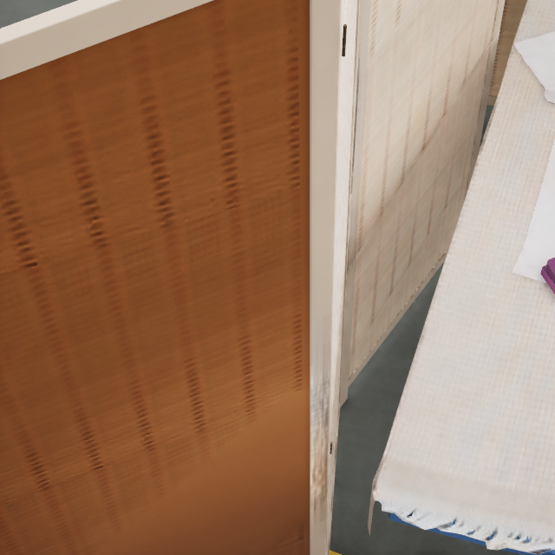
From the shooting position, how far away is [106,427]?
1306 millimetres

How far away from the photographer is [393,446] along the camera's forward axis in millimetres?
1712

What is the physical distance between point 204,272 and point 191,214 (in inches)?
3.82

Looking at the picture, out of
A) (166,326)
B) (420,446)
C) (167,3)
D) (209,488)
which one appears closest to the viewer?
(167,3)

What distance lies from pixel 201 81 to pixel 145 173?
10.1 cm

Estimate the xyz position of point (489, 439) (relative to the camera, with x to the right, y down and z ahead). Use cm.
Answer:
(30.6, 23.4, 171.5)

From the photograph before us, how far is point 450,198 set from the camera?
253.8cm

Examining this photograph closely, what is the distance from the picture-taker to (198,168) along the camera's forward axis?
104.2 cm

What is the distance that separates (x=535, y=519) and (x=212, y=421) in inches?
20.47

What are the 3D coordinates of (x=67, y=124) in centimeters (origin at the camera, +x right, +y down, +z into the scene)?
(-16.4, -11.9, 92.4)

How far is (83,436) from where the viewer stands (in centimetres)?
129.8

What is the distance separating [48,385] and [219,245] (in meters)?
0.226

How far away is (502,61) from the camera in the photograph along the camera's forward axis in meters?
2.893

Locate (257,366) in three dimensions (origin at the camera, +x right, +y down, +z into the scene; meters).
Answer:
(-0.023, 0.102, 1.363)

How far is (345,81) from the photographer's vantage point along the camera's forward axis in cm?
131.6

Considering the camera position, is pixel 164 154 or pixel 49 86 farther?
pixel 164 154

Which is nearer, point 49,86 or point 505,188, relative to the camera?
point 49,86

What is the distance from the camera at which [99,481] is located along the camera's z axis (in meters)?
1.395

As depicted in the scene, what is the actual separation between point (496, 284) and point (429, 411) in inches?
9.96

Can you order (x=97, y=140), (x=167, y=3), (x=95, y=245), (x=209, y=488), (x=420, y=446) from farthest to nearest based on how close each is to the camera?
1. (x=420, y=446)
2. (x=209, y=488)
3. (x=95, y=245)
4. (x=97, y=140)
5. (x=167, y=3)

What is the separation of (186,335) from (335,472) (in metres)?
1.276

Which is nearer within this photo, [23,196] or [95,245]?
[23,196]

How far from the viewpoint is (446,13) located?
6.387ft
